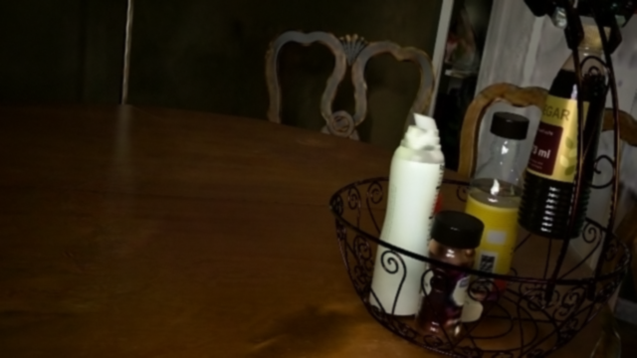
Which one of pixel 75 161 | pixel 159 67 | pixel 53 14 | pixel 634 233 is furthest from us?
pixel 159 67

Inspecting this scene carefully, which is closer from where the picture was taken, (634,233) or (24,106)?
(634,233)

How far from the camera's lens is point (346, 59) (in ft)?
6.728

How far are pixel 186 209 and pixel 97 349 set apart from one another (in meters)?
0.384

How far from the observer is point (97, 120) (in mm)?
1406

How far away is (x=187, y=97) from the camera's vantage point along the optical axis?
1.927m

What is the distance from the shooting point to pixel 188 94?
1.927 meters

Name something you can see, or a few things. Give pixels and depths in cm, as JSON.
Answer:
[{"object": "dark wire basket", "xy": [590, 291], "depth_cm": 61.7}, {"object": "chair", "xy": [355, 50], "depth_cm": 204.4}]

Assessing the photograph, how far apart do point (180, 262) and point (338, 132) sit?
127.9 centimetres

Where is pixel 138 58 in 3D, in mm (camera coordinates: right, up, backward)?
(-432, 291, -1751)

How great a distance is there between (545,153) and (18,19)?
115.5 cm

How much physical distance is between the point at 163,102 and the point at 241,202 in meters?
0.880

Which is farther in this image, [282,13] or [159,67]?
[282,13]

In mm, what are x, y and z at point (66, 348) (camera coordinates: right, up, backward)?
(-216, -145, -624)

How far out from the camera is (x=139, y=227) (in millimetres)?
912

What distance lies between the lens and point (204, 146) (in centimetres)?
133.1

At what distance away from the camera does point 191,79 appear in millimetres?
1920

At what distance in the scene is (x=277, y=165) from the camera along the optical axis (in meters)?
1.276
